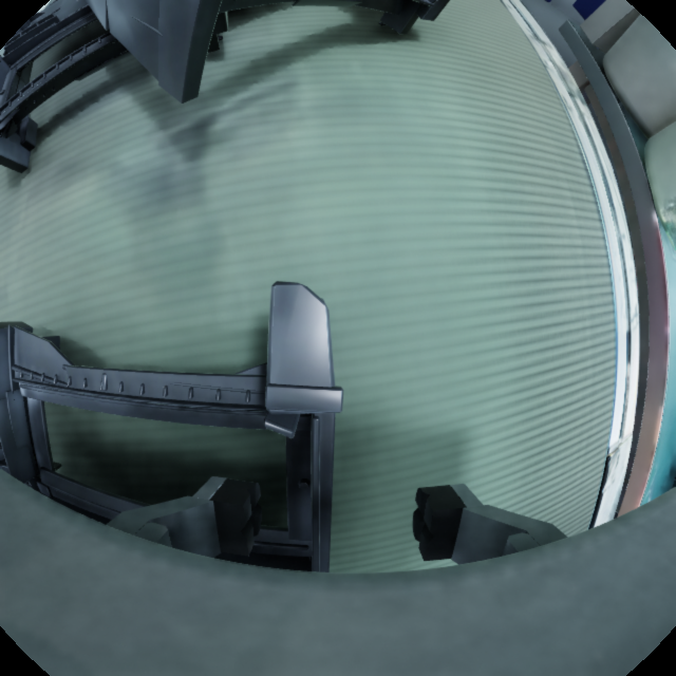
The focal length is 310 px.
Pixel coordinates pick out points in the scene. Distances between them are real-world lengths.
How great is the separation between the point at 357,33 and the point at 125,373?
22.6cm

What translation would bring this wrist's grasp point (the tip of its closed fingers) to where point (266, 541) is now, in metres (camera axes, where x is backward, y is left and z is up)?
(-0.011, 0.027, -0.025)

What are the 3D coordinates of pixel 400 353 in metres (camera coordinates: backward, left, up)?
(-0.140, -0.029, -0.007)

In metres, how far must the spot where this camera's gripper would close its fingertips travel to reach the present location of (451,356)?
0.091

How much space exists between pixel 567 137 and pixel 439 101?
11.0 centimetres

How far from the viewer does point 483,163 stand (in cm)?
13.9

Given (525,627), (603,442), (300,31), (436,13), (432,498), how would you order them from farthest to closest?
(603,442)
(300,31)
(436,13)
(432,498)
(525,627)

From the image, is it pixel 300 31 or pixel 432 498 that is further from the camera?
pixel 300 31

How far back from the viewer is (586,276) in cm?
15.0

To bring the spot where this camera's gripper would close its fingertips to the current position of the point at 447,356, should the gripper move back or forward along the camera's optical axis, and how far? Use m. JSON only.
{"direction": "forward", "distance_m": 0.058}

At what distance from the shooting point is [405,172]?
0.135 meters

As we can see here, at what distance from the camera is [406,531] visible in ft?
0.487

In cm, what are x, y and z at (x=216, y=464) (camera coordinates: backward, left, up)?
(-13.5, 6.1, -6.3)

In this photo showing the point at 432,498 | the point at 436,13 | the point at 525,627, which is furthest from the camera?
the point at 436,13

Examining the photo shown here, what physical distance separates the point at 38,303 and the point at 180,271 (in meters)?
0.104

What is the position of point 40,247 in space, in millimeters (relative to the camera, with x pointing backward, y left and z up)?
(-115, 177, 54)

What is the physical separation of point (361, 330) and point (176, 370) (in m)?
0.089

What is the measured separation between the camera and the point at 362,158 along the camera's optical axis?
0.434 ft

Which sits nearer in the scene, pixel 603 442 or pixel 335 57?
pixel 335 57

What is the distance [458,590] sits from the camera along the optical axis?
2.8 centimetres

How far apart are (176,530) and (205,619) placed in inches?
1.66

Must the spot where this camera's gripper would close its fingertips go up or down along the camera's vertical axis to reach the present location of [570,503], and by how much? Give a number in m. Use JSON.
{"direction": "down", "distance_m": 0.075}

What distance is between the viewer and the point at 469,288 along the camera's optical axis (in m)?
0.142

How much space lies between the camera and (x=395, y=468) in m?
0.144

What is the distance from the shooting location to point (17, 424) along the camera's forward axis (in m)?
0.084

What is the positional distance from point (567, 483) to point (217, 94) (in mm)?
335

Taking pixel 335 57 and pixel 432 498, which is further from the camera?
pixel 335 57
